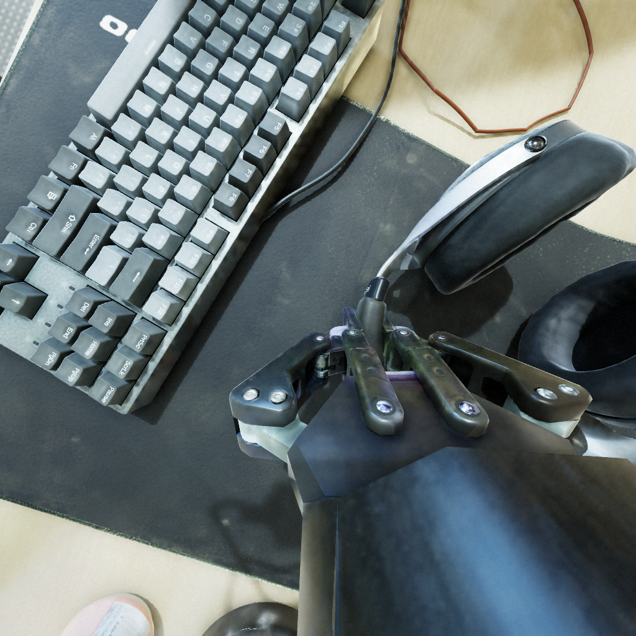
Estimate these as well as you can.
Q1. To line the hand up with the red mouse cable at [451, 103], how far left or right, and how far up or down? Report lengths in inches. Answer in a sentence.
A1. Pointing the fingers straight at the red mouse cable at [451, 103] calls for a shift of 3.3 inches to the right and 6.2 inches up.

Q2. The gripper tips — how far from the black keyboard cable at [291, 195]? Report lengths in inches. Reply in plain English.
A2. Straight-line range from the fingertips to the black keyboard cable at [291, 195]: 4.4 inches.

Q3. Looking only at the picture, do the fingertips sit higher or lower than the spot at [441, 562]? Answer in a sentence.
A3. The fingertips are higher in the picture.

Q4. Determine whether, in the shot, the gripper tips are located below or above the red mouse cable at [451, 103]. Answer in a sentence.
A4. In the shot, the gripper tips are below the red mouse cable at [451, 103].

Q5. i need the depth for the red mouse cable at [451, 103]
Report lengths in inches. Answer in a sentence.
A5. The z-distance from the camera to the red mouse cable at [451, 103] is 7.8 inches.

